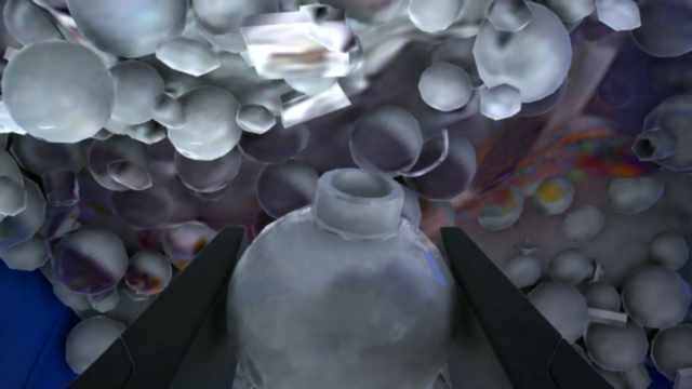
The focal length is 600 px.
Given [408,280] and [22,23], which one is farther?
[22,23]

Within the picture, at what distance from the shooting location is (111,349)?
82 millimetres

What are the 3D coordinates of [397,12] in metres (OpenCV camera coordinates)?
(0.017, -0.061, 0.201)

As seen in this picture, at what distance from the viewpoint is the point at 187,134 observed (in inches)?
8.46

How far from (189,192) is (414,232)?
8.39 inches

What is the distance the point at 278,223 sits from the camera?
0.098m

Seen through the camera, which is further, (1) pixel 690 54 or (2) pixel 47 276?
(2) pixel 47 276

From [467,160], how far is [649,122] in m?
0.088

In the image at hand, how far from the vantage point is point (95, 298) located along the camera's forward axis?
0.302 m

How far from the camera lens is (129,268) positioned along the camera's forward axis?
0.989ft

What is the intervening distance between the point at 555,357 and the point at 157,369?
5.3cm

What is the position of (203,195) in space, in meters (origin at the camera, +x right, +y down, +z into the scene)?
(-0.067, 0.000, 0.281)

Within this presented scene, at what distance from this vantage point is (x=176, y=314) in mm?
89

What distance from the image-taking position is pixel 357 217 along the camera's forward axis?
88mm

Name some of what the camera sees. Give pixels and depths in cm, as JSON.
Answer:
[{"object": "grey ball", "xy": [337, 299], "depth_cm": 8.4}]

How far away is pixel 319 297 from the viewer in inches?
3.32

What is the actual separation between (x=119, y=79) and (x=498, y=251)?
0.215m

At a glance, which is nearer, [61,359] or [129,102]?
[129,102]
